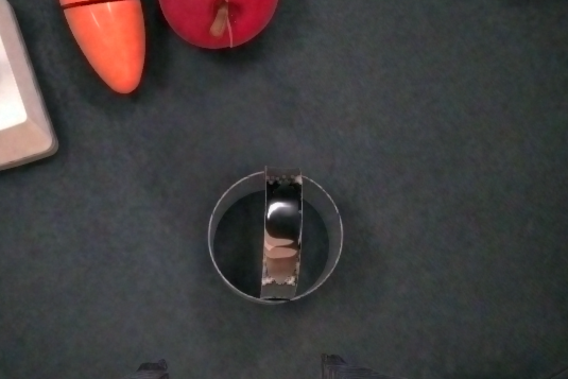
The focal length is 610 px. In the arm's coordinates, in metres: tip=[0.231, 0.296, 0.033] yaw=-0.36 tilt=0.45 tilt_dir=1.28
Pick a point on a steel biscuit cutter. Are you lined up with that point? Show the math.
Steel biscuit cutter: pixel (289, 201)
Going straight down, the gripper lands at: (242, 350)
Error right in the image ≈ 0.016 m
Error up in the image ≈ 0.055 m
Image right, in the arm's axes = (cos(yaw), sin(yaw)) = (cos(-0.36), sin(-0.36)) = (0.936, -0.352)
Image up, in the arm's axes = (-sin(yaw), cos(yaw)) = (0.352, 0.936)
Move = error right * image right + error up * image up = 0.016 * (0.936, -0.352) + 0.055 * (0.352, 0.936) = (0.034, 0.046) m
Goal = tip + move = (0.231, 0.296) + (0.034, 0.046) = (0.265, 0.342) m
Length of the move = sqrt(0.034^2 + 0.046^2) = 0.057 m
Lined up (within 0.02 m)? 0.057 >= 0.02, so no
